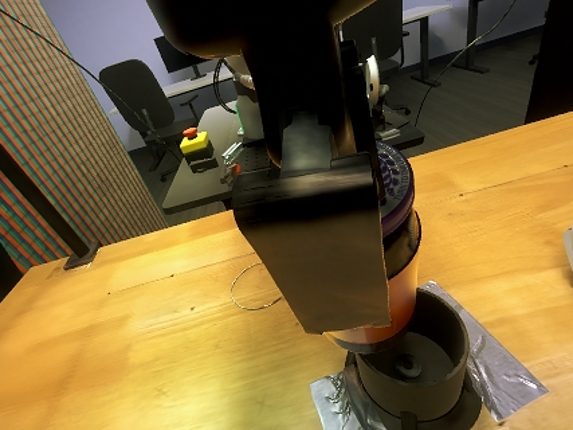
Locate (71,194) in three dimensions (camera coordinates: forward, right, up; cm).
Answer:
(106.0, -74.7, 7.2)

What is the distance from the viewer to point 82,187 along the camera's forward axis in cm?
112.3

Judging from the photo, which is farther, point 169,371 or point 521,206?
point 521,206

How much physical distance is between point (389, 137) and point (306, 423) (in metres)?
0.592

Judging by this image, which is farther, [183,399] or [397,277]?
[183,399]

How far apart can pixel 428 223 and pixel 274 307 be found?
0.747 ft

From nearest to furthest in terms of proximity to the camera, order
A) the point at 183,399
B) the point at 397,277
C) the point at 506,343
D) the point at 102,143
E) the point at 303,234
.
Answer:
the point at 303,234 → the point at 397,277 → the point at 506,343 → the point at 183,399 → the point at 102,143

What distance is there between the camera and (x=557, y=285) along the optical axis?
29.3 cm

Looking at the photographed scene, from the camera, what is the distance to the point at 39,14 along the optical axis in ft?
3.746

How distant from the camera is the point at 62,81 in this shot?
116.7 cm

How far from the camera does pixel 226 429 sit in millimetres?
264

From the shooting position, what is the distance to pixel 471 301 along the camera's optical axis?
0.991ft

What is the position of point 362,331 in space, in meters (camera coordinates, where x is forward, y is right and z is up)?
(0.175, 0.043, -0.066)

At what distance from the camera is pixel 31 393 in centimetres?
34.8

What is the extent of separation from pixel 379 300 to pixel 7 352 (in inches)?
21.64

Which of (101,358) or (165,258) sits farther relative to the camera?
(165,258)

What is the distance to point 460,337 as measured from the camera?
0.728 ft

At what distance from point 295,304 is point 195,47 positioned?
0.067 meters

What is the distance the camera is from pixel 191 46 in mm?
71

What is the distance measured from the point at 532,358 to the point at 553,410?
1.53 inches

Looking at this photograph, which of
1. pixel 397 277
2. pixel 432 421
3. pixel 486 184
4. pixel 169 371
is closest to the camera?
pixel 397 277

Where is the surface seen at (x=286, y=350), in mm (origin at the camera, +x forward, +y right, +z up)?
(310, 0, -136)

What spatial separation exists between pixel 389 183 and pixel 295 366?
230mm
